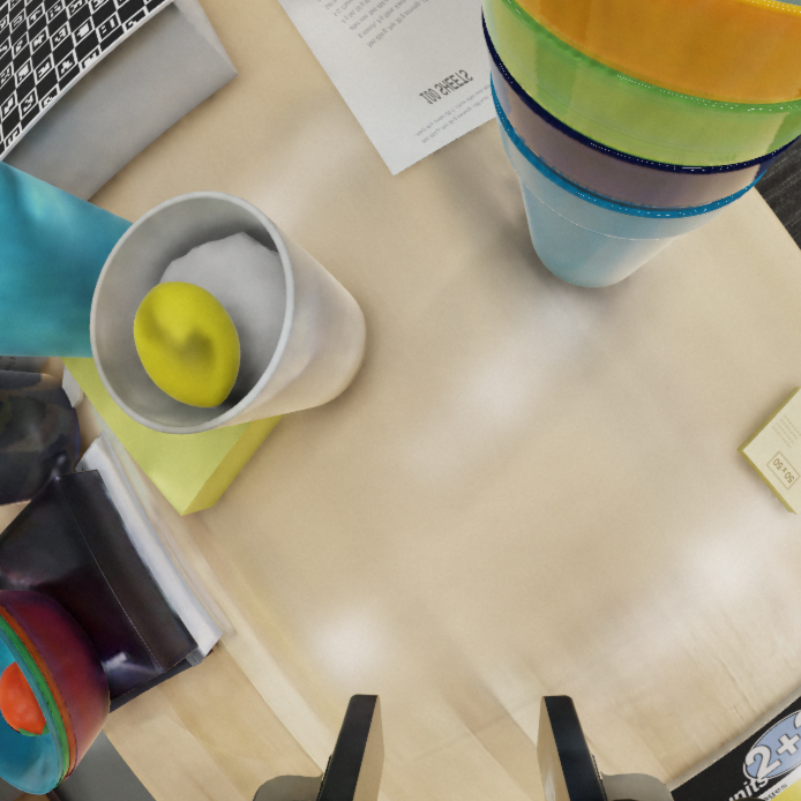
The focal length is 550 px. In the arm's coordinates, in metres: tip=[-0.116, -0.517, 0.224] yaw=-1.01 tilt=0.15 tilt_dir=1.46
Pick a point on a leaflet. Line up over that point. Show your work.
Leaflet: pixel (372, 4)
Spot straight below the gripper: (498, 548)
Error right in the image ≈ -0.077 m
Error up in the image ≈ 0.339 m
Image right, in the arm's axes = (cos(yaw), sin(yaw)) = (cos(-1.01), sin(-1.01)) = (0.532, -0.847)
Image up, in the arm's axes = (-sin(yaw), cos(yaw)) = (0.847, 0.532)
Move = error right × image right + error up × image up = -0.077 × (0.532, -0.847) + 0.339 × (0.847, 0.532) = (0.246, 0.246) m
Target = tip + move = (-0.116, -0.517) + (0.246, 0.246) = (0.130, -0.271) m
Distance to move = √(0.246² + 0.246²) = 0.348 m
Already lined up (within 0.02 m)? 0.348 ≥ 0.02, so no
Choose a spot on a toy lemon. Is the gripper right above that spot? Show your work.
Toy lemon: pixel (185, 346)
Spot straight below the gripper: (498, 548)
Error right in the image ≈ -0.097 m
Error up in the image ≈ 0.095 m
Image right, in the arm's axes = (cos(yaw), sin(yaw)) = (cos(-1.01), sin(-1.01)) = (0.532, -0.847)
Image up, in the arm's axes = (-sin(yaw), cos(yaw)) = (0.847, 0.532)
Move = error right × image right + error up × image up = -0.097 × (0.532, -0.847) + 0.095 × (0.847, 0.532) = (0.029, 0.133) m
Target = tip + move = (-0.116, -0.517) + (0.029, 0.133) = (-0.087, -0.384) m
Distance to move = √(0.029² + 0.133²) = 0.136 m
Lined up (within 0.02 m)? 0.136 ≥ 0.02, so no
